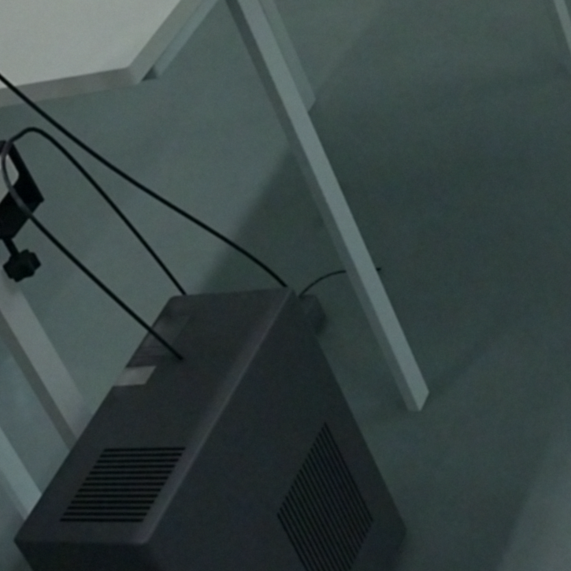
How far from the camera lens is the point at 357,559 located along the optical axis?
213.8 centimetres

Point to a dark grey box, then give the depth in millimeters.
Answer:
(167, 564), 1794 millimeters

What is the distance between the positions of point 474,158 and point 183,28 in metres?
1.06

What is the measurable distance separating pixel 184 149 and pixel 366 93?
380 mm

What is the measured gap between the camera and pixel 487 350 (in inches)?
99.57

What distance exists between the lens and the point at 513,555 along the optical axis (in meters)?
2.17

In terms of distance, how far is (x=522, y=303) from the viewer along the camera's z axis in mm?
2588

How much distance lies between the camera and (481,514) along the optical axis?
2.25 meters

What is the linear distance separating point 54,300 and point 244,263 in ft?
1.26

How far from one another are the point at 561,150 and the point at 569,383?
61.2cm

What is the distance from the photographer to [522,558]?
215.5 centimetres

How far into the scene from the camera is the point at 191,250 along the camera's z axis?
309.8 cm

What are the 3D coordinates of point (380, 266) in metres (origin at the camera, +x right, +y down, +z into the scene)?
(0.154, -0.030, 2.818)

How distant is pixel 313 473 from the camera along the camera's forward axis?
2.06m

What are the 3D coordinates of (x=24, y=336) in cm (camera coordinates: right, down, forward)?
(-29.3, 5.7, 194.5)
